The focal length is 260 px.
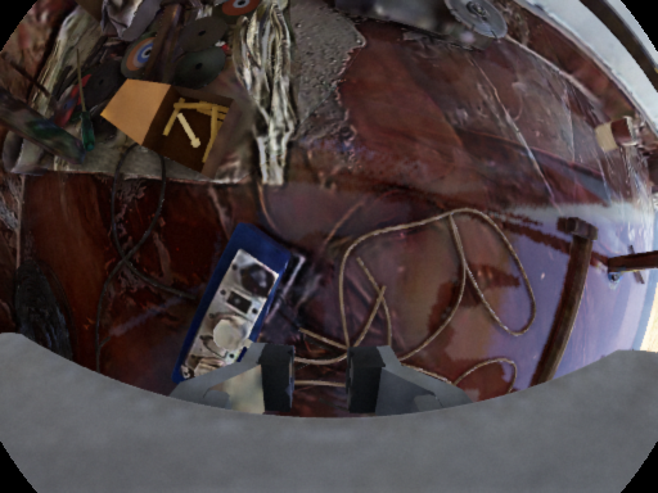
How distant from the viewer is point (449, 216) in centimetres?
34.3

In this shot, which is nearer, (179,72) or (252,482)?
(252,482)

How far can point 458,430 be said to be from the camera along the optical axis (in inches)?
1.19

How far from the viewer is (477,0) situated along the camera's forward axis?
243 mm

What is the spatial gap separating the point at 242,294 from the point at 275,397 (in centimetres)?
22.8

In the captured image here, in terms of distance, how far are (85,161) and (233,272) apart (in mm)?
379

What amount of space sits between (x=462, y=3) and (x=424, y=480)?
50.0 cm

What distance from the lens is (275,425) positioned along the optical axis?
0.03 m

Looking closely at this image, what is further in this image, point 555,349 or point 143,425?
point 555,349

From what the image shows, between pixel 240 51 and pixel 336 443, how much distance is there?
43.7cm

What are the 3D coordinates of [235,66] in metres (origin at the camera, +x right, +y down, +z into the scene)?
(-0.134, -0.260, 0.300)

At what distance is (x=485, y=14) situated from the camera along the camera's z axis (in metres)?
0.24

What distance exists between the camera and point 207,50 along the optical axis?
1.007 ft

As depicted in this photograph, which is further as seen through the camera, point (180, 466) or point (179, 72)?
point (179, 72)

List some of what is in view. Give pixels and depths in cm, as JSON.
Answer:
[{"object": "crumpled sheet", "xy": [243, 63], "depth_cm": 30.3}, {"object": "grinding disc", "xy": [189, 69], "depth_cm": 30.8}, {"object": "hammer", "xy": [571, 312], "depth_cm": 35.1}, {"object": "black cable coil", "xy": [54, 311], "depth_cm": 30.0}, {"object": "open box", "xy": [148, 123], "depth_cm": 27.0}]

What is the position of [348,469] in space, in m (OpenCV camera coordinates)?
(0.003, 0.028, 0.025)

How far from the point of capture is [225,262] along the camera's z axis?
28.6 centimetres

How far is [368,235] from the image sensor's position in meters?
0.34
